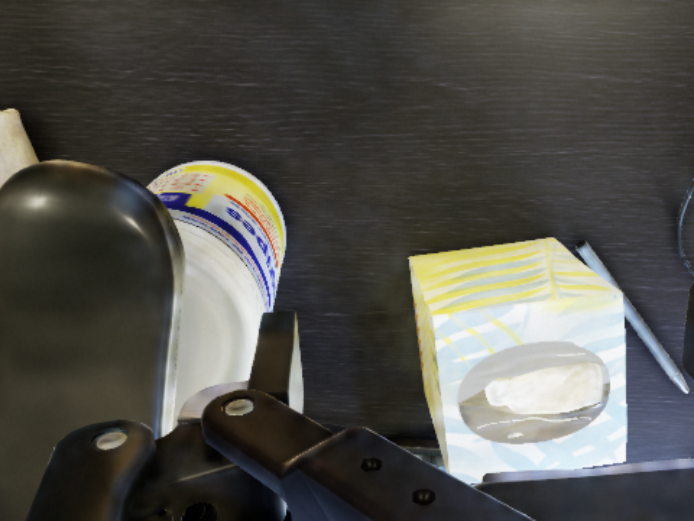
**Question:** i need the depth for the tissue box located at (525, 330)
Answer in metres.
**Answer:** 0.411 m

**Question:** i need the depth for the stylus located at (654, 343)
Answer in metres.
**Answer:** 0.547 m

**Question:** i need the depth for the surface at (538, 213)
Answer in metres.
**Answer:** 0.525 m

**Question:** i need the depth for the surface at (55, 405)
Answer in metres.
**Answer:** 0.276 m

